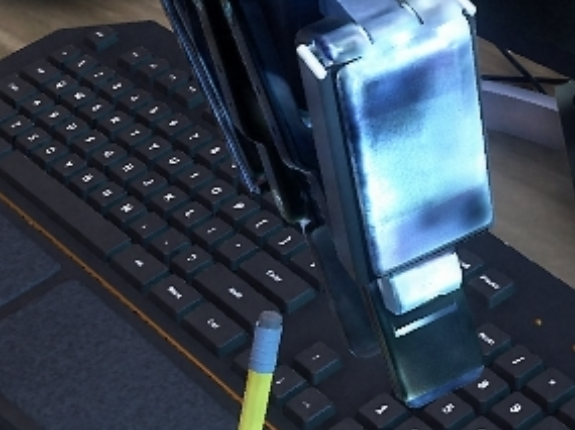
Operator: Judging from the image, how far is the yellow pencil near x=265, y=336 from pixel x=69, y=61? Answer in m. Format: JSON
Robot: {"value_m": 0.458}
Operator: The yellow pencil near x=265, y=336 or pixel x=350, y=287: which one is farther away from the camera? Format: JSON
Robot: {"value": "yellow pencil near x=265, y=336"}
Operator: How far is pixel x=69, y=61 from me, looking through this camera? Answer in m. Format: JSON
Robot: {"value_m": 0.924}
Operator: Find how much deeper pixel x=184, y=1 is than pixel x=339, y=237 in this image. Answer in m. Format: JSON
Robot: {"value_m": 0.067}
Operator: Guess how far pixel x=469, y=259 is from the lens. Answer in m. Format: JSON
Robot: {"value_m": 0.730}
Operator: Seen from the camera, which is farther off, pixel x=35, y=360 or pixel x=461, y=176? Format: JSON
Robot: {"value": "pixel x=35, y=360"}
